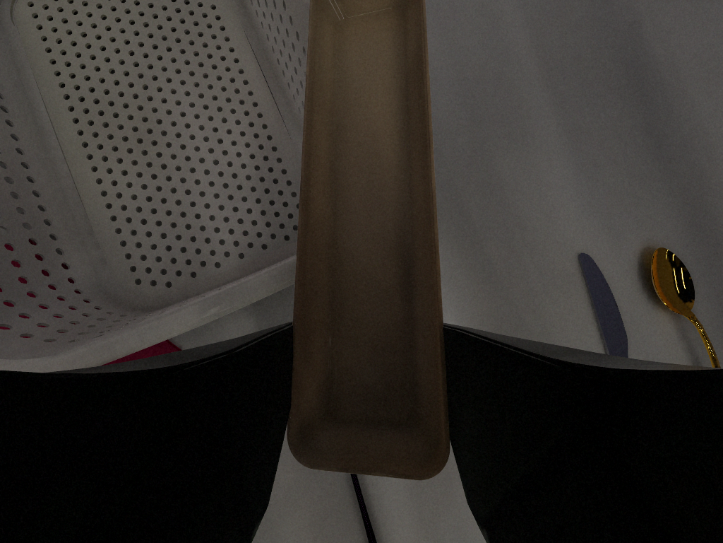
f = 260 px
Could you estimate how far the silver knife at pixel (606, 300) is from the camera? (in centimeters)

23.8 centimeters

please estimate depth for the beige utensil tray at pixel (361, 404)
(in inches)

3.8 inches

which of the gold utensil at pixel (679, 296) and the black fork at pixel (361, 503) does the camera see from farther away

the gold utensil

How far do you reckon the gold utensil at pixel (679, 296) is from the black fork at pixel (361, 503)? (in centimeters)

33.3 centimeters

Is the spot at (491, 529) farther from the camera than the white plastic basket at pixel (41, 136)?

no

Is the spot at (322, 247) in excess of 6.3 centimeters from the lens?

yes

